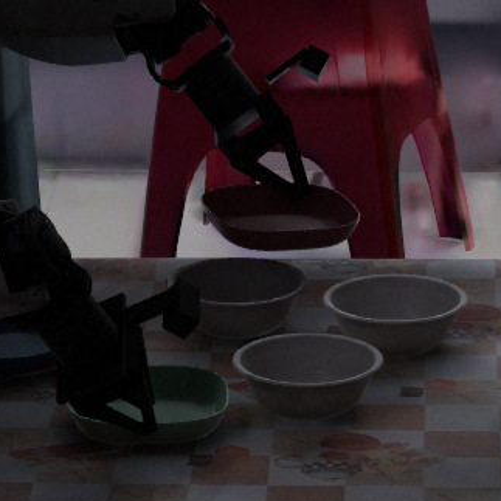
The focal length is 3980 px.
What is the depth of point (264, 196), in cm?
388.7
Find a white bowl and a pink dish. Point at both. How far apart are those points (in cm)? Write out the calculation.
White bowl: at (407, 312), depth ≈ 378.8 cm
Pink dish: at (225, 207), depth ≈ 387.0 cm
Difference across the image ≈ 20.1 cm
Depth difference = 387.0 - 378.8 = 8.2 cm
Straight-line distance = √(difference across the image² + depth difference²) = √(20.1² + 8.2²) = 21.7 cm
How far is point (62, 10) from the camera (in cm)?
387.5
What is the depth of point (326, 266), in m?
3.93
